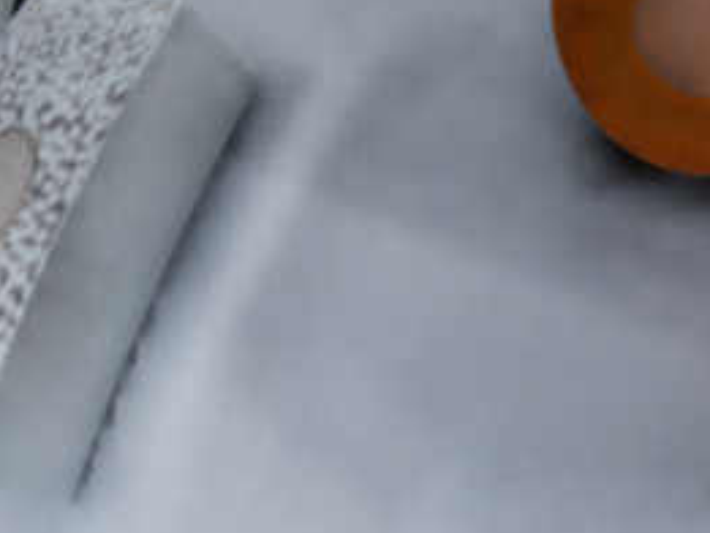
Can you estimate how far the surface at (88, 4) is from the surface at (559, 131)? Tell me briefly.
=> About 7.3 centimeters, straight-line.
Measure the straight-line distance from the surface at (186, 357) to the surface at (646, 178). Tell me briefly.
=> About 6.5 centimeters apart.
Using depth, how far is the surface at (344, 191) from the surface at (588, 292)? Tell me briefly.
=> I get 3.6 centimeters.
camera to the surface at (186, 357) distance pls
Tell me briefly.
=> Its depth is about 10.6 centimeters.
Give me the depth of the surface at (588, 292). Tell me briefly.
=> That's 8.5 centimeters.
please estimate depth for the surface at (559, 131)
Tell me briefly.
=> That's 9.4 centimeters.
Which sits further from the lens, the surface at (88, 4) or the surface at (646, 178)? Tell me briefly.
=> It would be the surface at (88, 4).
